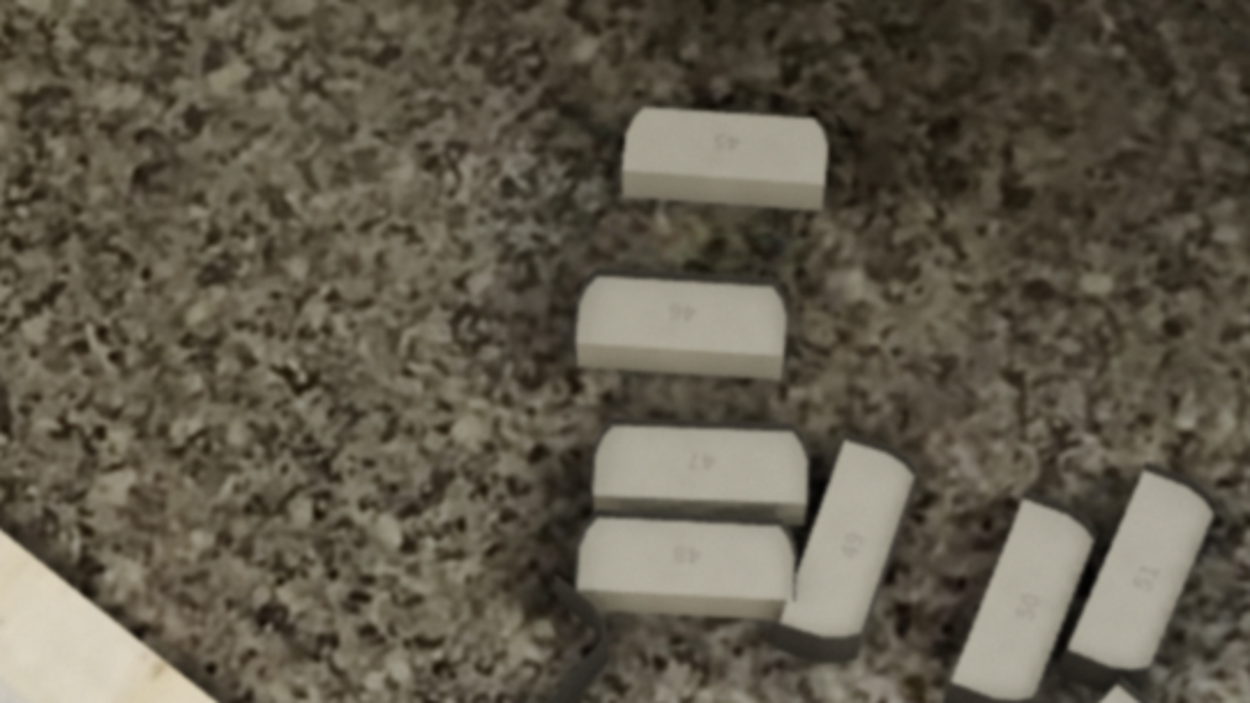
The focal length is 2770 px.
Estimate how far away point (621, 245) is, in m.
0.929
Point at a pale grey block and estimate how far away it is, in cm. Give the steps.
Location: (704, 314)
Edge pixels: (574, 315), (788, 329)
Size in the image = √((788 − 574)² + (329 − 315)²) = 214 px
Physical size ≈ 6.9 cm
Distance = focal length × physical size ÷ size in the image = 2770 × 6.9 ÷ 214 = 89.3 cm
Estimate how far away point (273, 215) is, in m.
0.943
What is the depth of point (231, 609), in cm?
89.0
